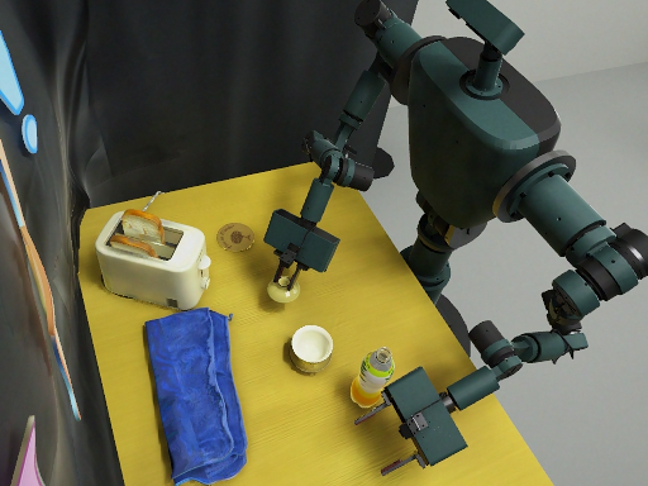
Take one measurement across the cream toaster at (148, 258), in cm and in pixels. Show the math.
True size ≈ 25.2 cm
Edges: (95, 245), (208, 273)
Size in pixels = √((208 - 95)² + (273 - 245)²) = 116 px
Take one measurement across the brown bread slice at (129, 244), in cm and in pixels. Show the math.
True size ≈ 9.0 cm
Edges: (110, 239), (155, 251)
Size in pixels = √((155 - 110)² + (251 - 239)²) = 47 px
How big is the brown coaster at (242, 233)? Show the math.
True size ≈ 9.7 cm
Edges: (216, 237), (254, 237)
Size in pixels = 254 - 216 = 38 px
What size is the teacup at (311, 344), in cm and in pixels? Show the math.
True size ≈ 8.8 cm
Edges: (292, 344), (332, 344)
Size in pixels = 332 - 292 = 40 px
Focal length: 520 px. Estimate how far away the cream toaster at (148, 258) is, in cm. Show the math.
Distance from the camera = focal length × true size / size in pixels = 520 × 25.2 / 116 = 113.0 cm
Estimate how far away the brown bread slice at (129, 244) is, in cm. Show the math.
Distance from the camera = focal length × true size / size in pixels = 520 × 9.0 / 47 = 99.6 cm
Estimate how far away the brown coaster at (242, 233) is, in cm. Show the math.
Distance from the camera = focal length × true size / size in pixels = 520 × 9.7 / 38 = 132.7 cm
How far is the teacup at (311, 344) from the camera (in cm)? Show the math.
Distance from the camera = focal length × true size / size in pixels = 520 × 8.8 / 40 = 114.4 cm
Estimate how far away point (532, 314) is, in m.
2.26
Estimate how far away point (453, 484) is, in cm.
103.5
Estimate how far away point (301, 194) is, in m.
1.49
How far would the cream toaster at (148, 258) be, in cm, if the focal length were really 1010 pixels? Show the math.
Distance from the camera = focal length × true size / size in pixels = 1010 × 25.2 / 116 = 219.4 cm
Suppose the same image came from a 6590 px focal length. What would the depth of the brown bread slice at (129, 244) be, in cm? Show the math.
Distance from the camera = focal length × true size / size in pixels = 6590 × 9.0 / 47 = 1261.9 cm
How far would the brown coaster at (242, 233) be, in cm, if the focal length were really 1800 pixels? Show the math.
Distance from the camera = focal length × true size / size in pixels = 1800 × 9.7 / 38 = 459.5 cm
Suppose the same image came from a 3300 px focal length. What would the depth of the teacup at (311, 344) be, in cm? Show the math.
Distance from the camera = focal length × true size / size in pixels = 3300 × 8.8 / 40 = 726.0 cm
